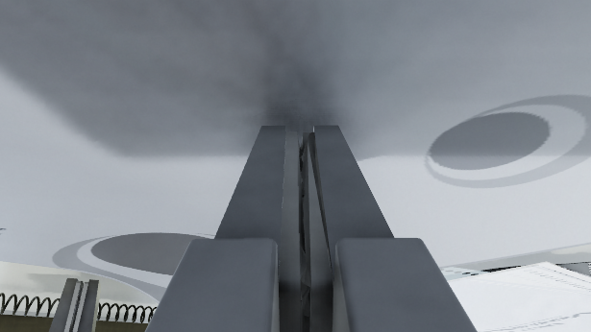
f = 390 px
The camera depth at the spot at (164, 107) is 2.7 in.
Straight-line distance, the spot at (24, 114) to the spot at (132, 199): 1.5 in.
From the lens, the spot at (22, 151) is about 3.2 in away.
